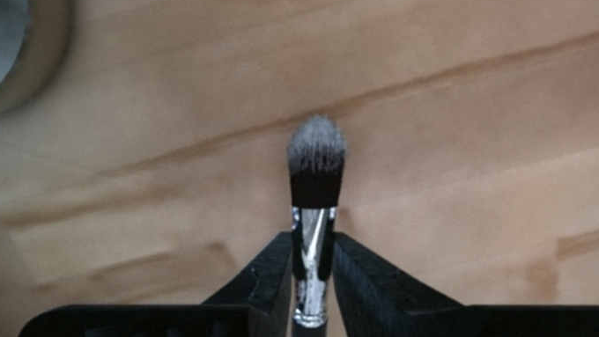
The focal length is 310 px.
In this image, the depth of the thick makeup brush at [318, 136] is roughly 9.0 centimeters.
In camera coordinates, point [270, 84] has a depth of 13.1 centimeters.
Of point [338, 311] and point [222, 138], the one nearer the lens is point [222, 138].
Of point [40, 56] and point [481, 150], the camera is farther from point [481, 150].
